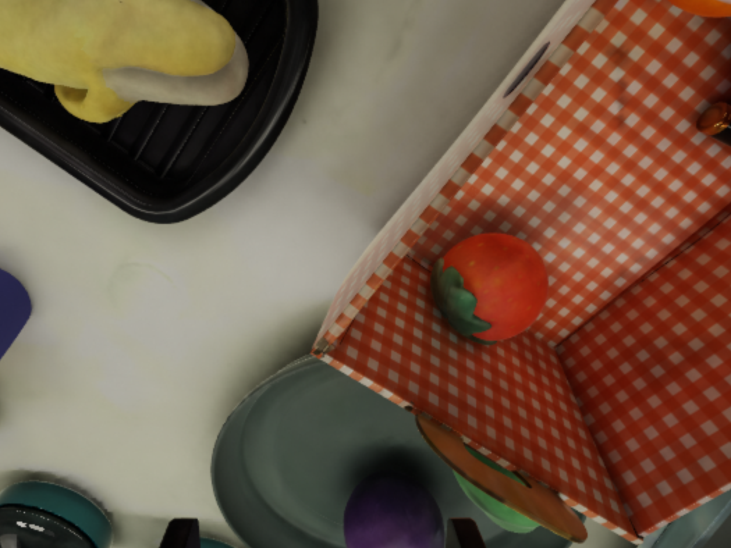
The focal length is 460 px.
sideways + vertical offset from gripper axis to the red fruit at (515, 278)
Right 0.09 m / up 0.04 m.
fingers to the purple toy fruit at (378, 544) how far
0.20 m.
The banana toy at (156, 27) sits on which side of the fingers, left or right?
Left.
